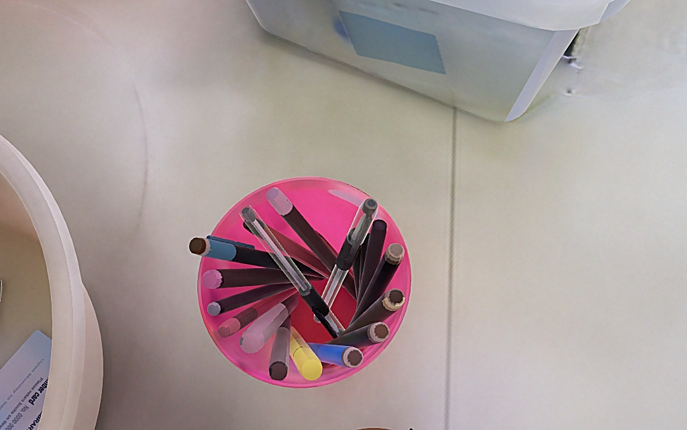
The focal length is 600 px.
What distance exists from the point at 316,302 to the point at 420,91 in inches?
8.28

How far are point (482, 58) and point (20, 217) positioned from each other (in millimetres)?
355

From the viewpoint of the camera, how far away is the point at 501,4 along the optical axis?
32.8cm

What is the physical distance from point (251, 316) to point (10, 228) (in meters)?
0.26

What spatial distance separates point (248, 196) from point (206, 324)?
75 mm

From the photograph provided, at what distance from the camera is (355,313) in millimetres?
379

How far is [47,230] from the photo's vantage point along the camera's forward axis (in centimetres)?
33.1

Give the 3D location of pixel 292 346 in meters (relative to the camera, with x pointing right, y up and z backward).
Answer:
(-0.031, -0.080, -0.366)

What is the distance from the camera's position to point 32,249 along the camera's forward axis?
0.48 metres

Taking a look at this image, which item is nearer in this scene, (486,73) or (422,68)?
(486,73)

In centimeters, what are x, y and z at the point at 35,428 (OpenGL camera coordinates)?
(-22.4, -15.5, -43.6)

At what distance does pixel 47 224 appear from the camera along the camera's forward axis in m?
0.33

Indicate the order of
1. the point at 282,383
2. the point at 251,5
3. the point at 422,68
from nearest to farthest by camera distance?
the point at 282,383 < the point at 422,68 < the point at 251,5

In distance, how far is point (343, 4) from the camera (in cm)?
42.5

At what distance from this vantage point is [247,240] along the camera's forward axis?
371 mm

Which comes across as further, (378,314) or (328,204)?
(328,204)

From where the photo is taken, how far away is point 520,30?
0.36 meters
